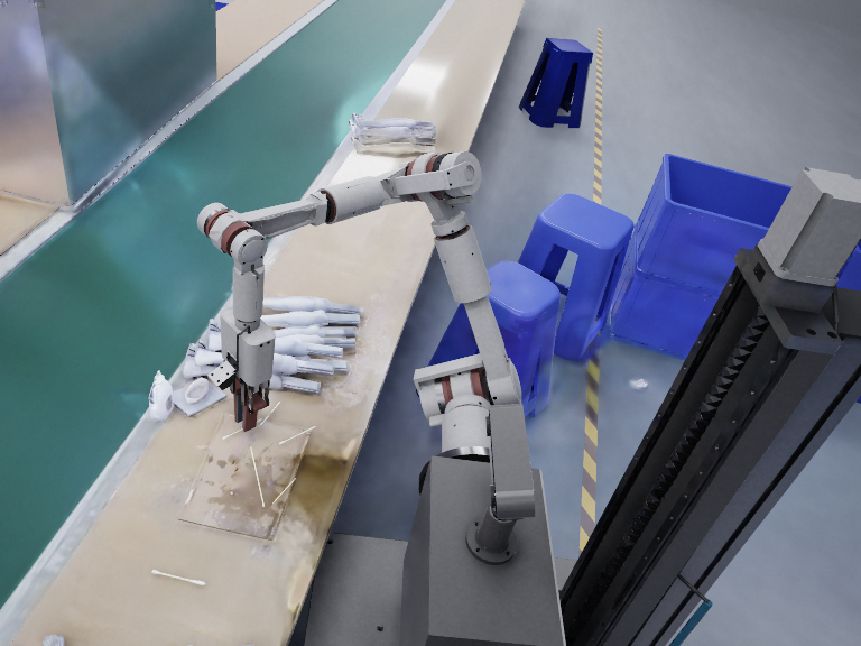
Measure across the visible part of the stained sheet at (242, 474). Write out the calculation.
Physical size ≈ 13.6 cm
Edges: (204, 462), (290, 490)
Apparent size = sqrt((290 - 204)^2 + (490 - 462)^2) = 90 px
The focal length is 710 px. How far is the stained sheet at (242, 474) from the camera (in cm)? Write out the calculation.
Distance = focal length * physical size / apparent size = 710 * 13.6 / 90 = 107.3 cm
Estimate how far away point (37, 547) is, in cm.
92.0
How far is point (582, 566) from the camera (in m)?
1.061
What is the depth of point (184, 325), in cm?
129.1
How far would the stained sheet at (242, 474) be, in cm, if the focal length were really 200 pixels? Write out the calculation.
Distance = focal length * physical size / apparent size = 200 * 13.6 / 90 = 30.2 cm
